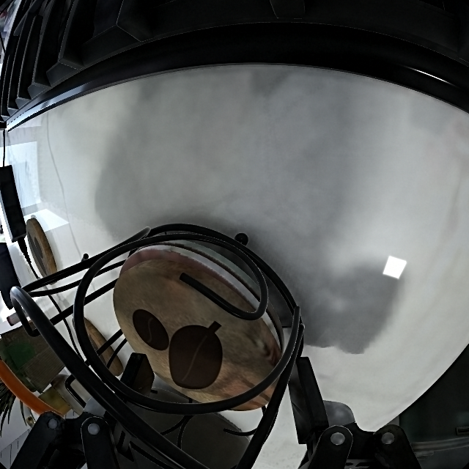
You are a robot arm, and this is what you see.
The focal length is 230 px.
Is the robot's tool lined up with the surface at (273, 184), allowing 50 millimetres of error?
no
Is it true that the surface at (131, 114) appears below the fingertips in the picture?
No.
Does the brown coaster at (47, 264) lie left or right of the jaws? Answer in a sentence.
Relative to my fingers, the brown coaster at (47, 264) is on my left.
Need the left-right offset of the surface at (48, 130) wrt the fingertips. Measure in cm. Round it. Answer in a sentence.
Lining my fingers up with the surface at (48, 130) takes a sideways move of 17 centimetres to the left.
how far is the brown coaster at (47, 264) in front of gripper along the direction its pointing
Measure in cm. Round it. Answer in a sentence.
Ignoring sideways offset, the brown coaster at (47, 264) is ahead of the fingertips along the gripper's pointing direction by 11 centimetres.
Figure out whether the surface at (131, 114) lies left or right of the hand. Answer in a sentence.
To bring the tool in line with the surface at (131, 114), nudge it left.
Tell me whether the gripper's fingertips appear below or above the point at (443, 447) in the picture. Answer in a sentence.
In the picture, the gripper's fingertips are above the point at (443, 447).
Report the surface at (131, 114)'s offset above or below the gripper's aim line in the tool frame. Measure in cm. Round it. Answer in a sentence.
For the arm to point straight at the surface at (131, 114), its up/down shift in the gripper's own frame is 12 centimetres up.
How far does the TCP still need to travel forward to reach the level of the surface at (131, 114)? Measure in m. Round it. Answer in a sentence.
The along-axis distance from the fingertips to the surface at (131, 114) works out to 0.05 metres.
